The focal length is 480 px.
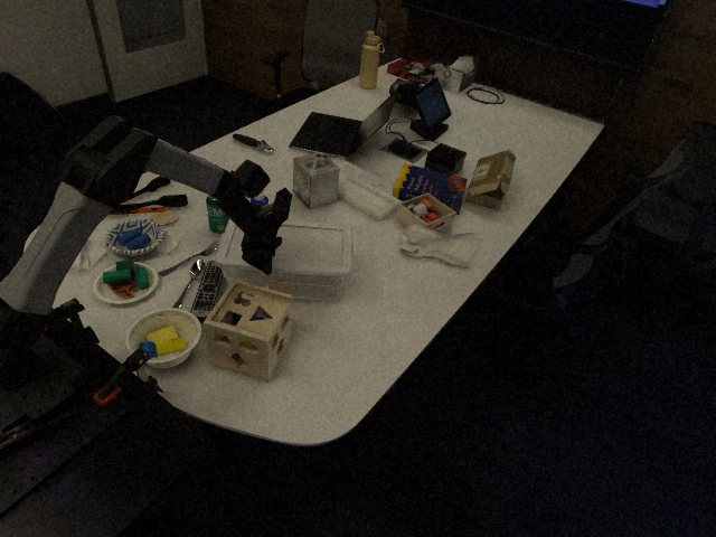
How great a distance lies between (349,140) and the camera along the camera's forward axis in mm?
1922

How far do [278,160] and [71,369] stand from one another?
1133mm

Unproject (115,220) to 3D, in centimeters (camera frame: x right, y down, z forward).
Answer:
(-71.1, -14.0, 139.9)

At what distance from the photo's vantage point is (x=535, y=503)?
1.674 metres

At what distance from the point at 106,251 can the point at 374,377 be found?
0.803 metres

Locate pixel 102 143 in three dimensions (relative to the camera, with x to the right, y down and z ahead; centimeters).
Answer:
(-39.3, -19.2, 73.2)

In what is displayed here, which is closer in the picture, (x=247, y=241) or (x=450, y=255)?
(x=247, y=241)

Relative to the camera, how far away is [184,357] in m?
1.033

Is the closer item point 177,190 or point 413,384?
point 177,190

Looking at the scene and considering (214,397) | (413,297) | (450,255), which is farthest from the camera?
(450,255)

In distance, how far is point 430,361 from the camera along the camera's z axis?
209.4 centimetres

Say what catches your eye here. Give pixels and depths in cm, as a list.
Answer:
- small wooden box [443, 212]: 156.5 cm
- patterned paper bowl [158, 235]: 133.7 cm
- wooden shape sorter cube [274, 308]: 103.6 cm
- brown cardboard box [496, 173]: 166.9 cm

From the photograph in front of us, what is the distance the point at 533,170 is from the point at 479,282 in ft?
2.619

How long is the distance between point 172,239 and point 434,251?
0.769 m

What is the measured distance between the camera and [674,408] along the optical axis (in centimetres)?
205.4

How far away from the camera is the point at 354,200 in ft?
5.185

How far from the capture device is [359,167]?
179.6 cm

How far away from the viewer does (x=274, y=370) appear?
1070 millimetres
